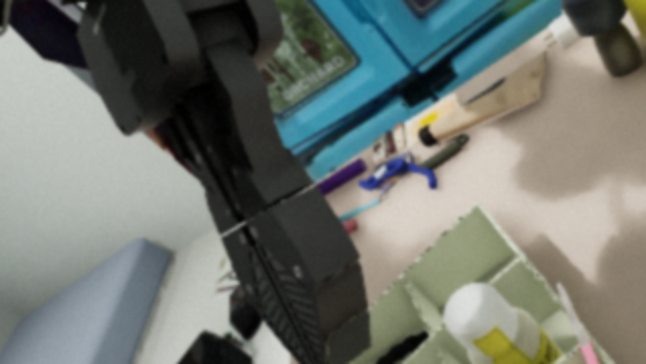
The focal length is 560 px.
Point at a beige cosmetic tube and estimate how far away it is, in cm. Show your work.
Location: (525, 90)
Edge pixels: (428, 146), (544, 73)
Size in the image = √((544 − 428)² + (146 − 73)²) = 137 px
True size ≈ 13.7 cm
Distance = focal length × true size ÷ size in the image = 560 × 13.7 ÷ 137 = 56.0 cm
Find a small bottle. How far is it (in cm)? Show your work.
Location: (482, 314)
Edge pixels: (469, 358), (523, 311)
Size in the image = √((523 − 469)² + (358 − 311)²) = 72 px
True size ≈ 4.3 cm
Distance = focal length × true size ÷ size in the image = 560 × 4.3 ÷ 72 = 33.4 cm
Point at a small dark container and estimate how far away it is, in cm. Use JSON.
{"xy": [584, 9], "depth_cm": 45.5}
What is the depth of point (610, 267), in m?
0.386
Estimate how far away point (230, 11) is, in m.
0.228
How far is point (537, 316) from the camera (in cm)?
38.6
